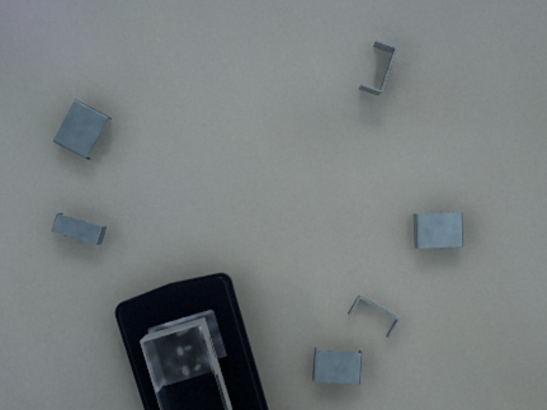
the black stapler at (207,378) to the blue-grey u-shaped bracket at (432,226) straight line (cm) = 7.2
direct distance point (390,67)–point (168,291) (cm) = 8.4
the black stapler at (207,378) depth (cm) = 26.9
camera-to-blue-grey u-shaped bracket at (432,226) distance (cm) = 28.5
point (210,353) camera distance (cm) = 25.8
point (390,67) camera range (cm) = 28.2
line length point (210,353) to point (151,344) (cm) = 1.7
